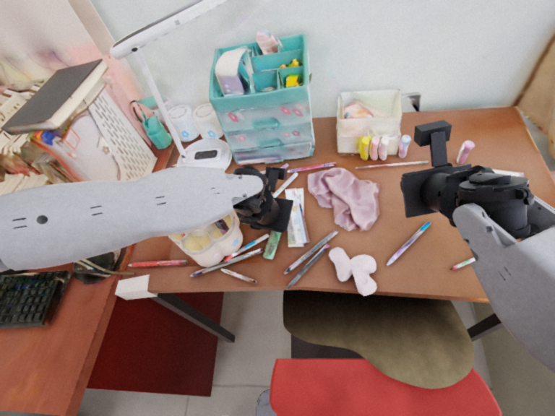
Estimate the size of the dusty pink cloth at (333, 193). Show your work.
Actual size ~ 19.3 cm
Edges: (307, 182), (379, 214)
Apparent size = sqrt((379 - 307)**2 + (214 - 182)**2) = 79 px
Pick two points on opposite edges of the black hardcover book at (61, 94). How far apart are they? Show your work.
Actual size ~ 22.3 cm
Edges: (24, 134), (96, 59)
Apparent size = sqrt((96 - 24)**2 + (134 - 59)**2) = 104 px
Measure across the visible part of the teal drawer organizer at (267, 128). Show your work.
Actual size ~ 23.3 cm
Edges: (209, 99), (310, 93)
Apparent size = sqrt((310 - 209)**2 + (99 - 93)**2) = 101 px
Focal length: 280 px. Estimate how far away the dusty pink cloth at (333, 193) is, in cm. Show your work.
Depth = focal length * actual size / apparent size = 280 * 19.3 / 79 = 68.4 cm
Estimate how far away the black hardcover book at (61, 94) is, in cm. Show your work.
Depth = focal length * actual size / apparent size = 280 * 22.3 / 104 = 60.0 cm
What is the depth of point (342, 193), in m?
0.695
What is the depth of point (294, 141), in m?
0.753
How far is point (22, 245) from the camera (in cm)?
32.3
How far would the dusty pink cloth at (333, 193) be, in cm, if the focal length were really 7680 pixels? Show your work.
Depth = focal length * actual size / apparent size = 7680 * 19.3 / 79 = 1876.3 cm
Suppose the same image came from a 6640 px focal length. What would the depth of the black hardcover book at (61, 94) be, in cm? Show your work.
Depth = focal length * actual size / apparent size = 6640 * 22.3 / 104 = 1423.8 cm
